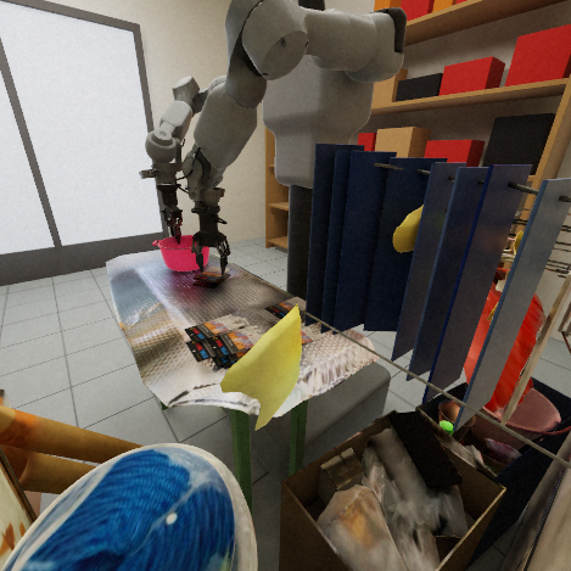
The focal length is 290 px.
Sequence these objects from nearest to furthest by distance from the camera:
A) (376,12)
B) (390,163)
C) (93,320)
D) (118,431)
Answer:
(390,163) < (376,12) < (118,431) < (93,320)

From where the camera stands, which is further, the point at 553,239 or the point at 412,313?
the point at 412,313

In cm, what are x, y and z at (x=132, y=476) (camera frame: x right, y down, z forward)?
(-16.7, 20.8, 31.0)

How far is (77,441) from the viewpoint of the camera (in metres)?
0.81

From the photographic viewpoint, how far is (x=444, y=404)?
79.6cm

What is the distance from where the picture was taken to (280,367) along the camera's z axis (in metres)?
0.29

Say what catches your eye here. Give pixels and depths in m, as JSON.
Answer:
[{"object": "long flat strip", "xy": [499, 201], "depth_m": 0.232}, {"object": "plastic bags", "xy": [414, 537], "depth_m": 0.497}]

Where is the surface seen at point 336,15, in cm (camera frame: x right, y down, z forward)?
(8.6, -45.7, 48.3)

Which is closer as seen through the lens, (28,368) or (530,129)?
(28,368)

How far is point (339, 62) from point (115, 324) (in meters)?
2.02

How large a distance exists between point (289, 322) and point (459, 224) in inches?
7.09

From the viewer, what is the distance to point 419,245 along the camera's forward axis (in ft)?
0.98

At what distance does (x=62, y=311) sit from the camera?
2092 mm

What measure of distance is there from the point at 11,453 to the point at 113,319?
154.3 centimetres

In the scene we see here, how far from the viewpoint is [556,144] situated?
1523 millimetres

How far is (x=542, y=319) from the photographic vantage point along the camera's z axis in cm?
69.7

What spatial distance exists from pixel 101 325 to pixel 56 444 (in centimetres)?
135.2

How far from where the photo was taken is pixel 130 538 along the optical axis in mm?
267
